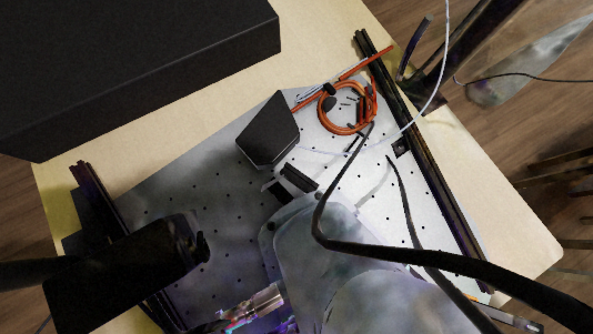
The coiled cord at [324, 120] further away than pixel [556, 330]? no
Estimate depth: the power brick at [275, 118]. 0.411 m
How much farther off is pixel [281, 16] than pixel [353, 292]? 0.328 m
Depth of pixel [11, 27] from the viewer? 0.397 m
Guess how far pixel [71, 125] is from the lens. 0.392 m
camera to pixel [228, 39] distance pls 0.398 m
